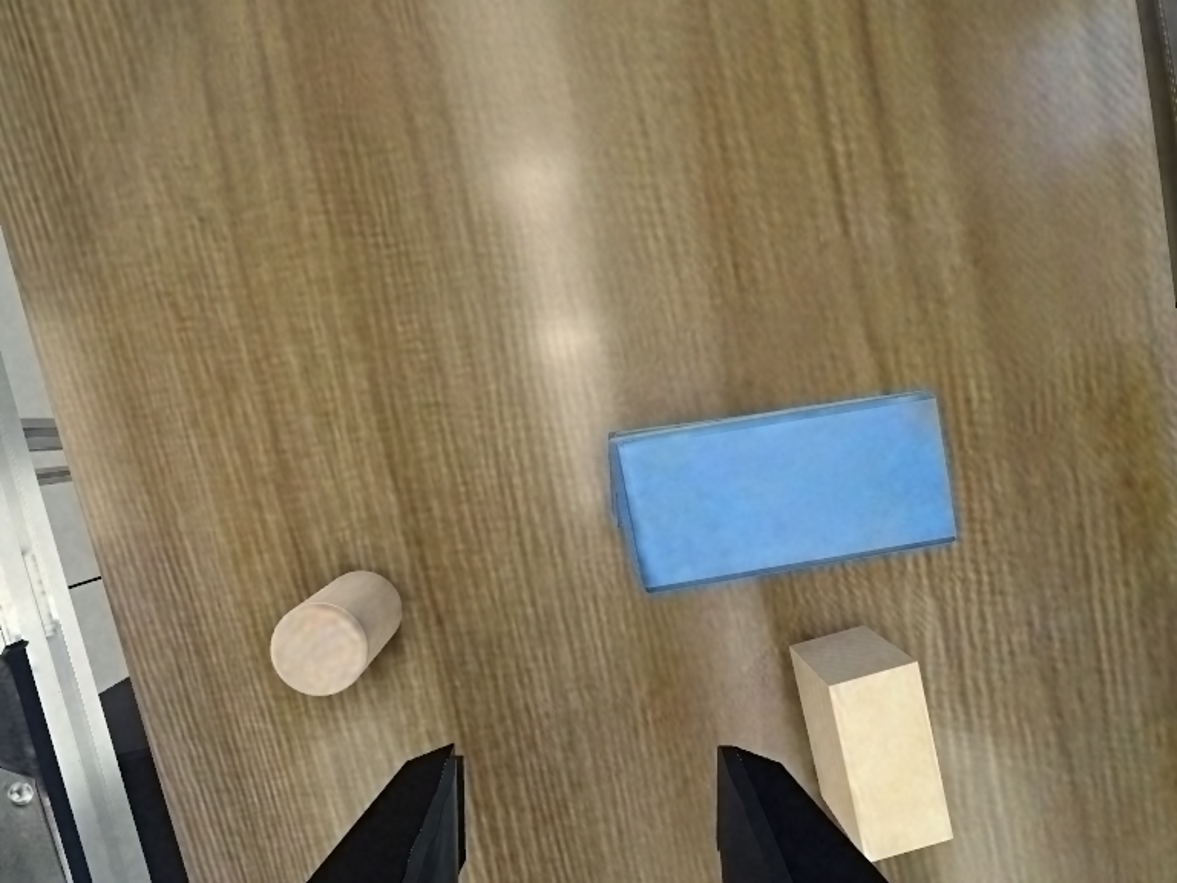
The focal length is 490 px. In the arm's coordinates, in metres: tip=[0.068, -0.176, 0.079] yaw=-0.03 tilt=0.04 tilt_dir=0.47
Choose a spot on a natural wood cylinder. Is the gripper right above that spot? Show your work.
Natural wood cylinder: at (340, 615)
Where the gripper would land: (583, 631)
Offset right in the image ≈ -0.074 m
Offset up in the image ≈ 0.020 m
Image right, in the arm's axes = (cos(yaw), sin(yaw)) = (cos(-0.03), sin(-0.03)) = (1.000, -0.030)
Image up, in the arm's axes = (-sin(yaw), cos(yaw)) = (0.030, 1.000)
Move = offset right * image right + offset up * image up = -0.074 * (1.000, -0.030) + 0.020 * (0.030, 1.000) = (-0.073, 0.022) m
New position = tip + move = (0.068, -0.176) + (-0.073, 0.022) = (-0.005, -0.154) m
Distance to move = sqrt((-0.073)^2 + 0.022^2) = 0.076 m
Lined up (within 0.02 m)? 0.076 >= 0.02, so no
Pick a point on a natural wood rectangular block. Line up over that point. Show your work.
Natural wood rectangular block: at (881, 811)
Where the gripper would land: (583, 631)
Offset right in the image ≈ 0.095 m
Offset up in the image ≈ -0.047 m
Image right, in the arm's axes = (cos(yaw), sin(yaw)) = (cos(-0.03), sin(-0.03)) = (1.000, -0.030)
Image up, in the arm's axes = (-sin(yaw), cos(yaw)) = (0.030, 1.000)
Move = offset right * image right + offset up * image up = 0.095 * (1.000, -0.030) + (-0.047) * (0.030, 1.000) = (0.094, -0.050) m
New position = tip + move = (0.068, -0.176) + (0.094, -0.050) = (0.162, -0.226) m
Distance to move = sqrt(0.094^2 + (-0.050)^2) = 0.106 m
Lined up to begin with (within 0.02 m)? 0.106 >= 0.02, so no
